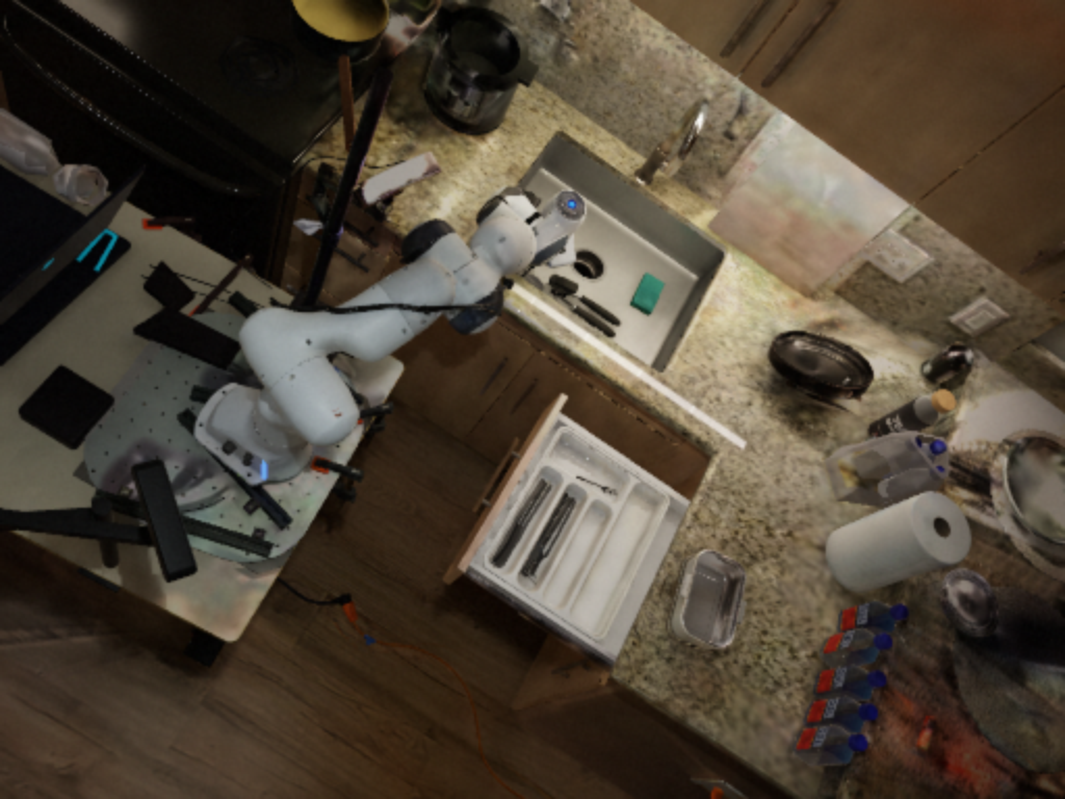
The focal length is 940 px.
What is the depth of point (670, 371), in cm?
214.7
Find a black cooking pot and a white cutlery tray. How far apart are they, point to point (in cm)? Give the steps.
Black cooking pot: at (473, 44), depth ≈ 220.6 cm
White cutlery tray: at (573, 583), depth ≈ 196.9 cm
Offset in the image plane ≈ 123.8 cm
Depth offset = 220.6 − 196.9 = 23.7 cm
Distance = √(offset in the image plane² + depth offset²) = √(123.8² + 23.7²) = 126.0 cm
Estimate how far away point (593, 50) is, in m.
2.20
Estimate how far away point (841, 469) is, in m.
2.21
